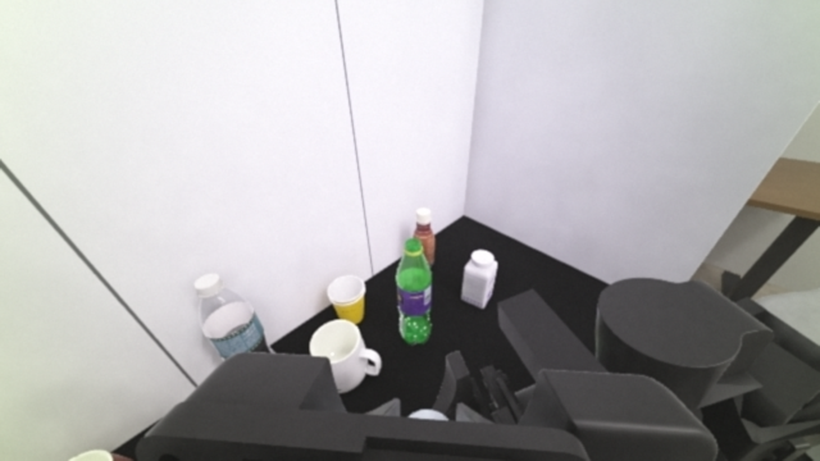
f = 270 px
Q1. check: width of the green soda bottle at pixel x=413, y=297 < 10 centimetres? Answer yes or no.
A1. yes

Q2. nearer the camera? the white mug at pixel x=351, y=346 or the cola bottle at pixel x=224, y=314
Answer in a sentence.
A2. Pretty sure it's the cola bottle.

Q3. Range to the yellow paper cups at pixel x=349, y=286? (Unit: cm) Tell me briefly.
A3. Close to 60.3 centimetres.

